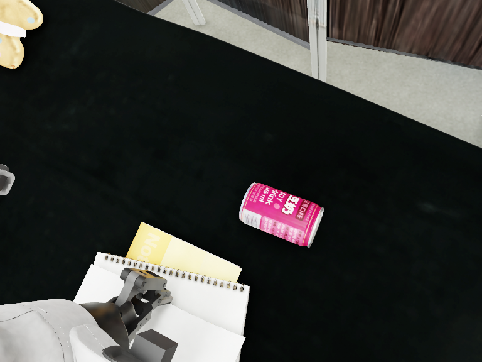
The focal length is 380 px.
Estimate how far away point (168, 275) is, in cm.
47.4
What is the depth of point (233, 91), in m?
0.53
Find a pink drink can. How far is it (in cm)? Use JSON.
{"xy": [274, 217], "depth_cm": 42.7}
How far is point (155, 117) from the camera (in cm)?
54.6
